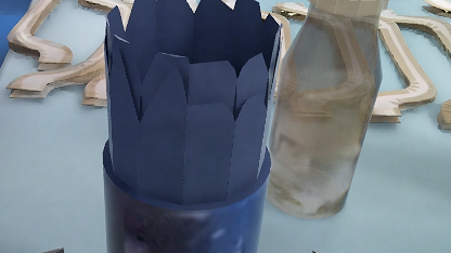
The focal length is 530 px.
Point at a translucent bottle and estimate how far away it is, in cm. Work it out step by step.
Pixel: (329, 123)
Edge pixels: (278, 82), (372, 109)
Apparent size = √((372 - 278)² + (109 - 82)²) = 98 px
Real size ≈ 6.1 cm
Depth = focal length × real size / apparent size = 530 × 6.1 / 98 = 33.0 cm
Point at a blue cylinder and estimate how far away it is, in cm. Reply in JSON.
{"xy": [164, 122], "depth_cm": 16.6}
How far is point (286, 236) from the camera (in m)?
0.37
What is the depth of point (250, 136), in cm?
17.7
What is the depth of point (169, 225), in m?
0.19
